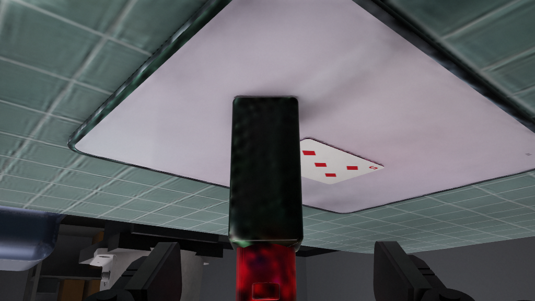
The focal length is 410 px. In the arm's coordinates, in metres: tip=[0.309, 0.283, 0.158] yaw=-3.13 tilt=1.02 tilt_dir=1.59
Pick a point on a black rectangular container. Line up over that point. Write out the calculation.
Black rectangular container: at (276, 234)
Spot straight below the gripper: (274, 53)
Error right in the picture ~ 0.000 m
Error up in the picture ~ -0.036 m
Picture right, in the arm's axes = (cos(yaw), sin(yaw)) = (cos(-3.13), sin(-3.13)) = (-1.000, -0.012)
Picture up, in the arm's axes = (-sin(yaw), cos(yaw)) = (0.012, -1.000)
Move = error right * picture right + error up * picture up = 0.000 * (-1.000, -0.012) + (-0.036) * (0.012, -1.000) = (0.000, 0.036) m
Goal = tip + move = (0.309, 0.283) + (0.000, 0.036) = (0.309, 0.319) m
Distance to move = sqrt(0.000**2 + 0.036**2) = 0.036 m
Lined up to begin with (within 0.02 m)? 0.036 >= 0.02, so no
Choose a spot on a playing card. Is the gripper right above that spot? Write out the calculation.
Playing card: at (349, 164)
Spot straight below the gripper: (274, 53)
Error right in the picture ~ 0.055 m
Error up in the picture ~ -0.141 m
Picture right, in the arm's axes = (cos(yaw), sin(yaw)) = (cos(-3.13), sin(-3.13)) = (-1.000, -0.012)
Picture up, in the arm's axes = (-sin(yaw), cos(yaw)) = (0.012, -1.000)
Move = error right * picture right + error up * picture up = 0.055 * (-1.000, -0.012) + (-0.141) * (0.012, -1.000) = (-0.057, 0.140) m
Goal = tip + move = (0.309, 0.283) + (-0.057, 0.140) = (0.252, 0.423) m
Distance to move = sqrt((-0.057)**2 + 0.140**2) = 0.151 m
Lined up (within 0.02 m)? 0.151 >= 0.02, so no
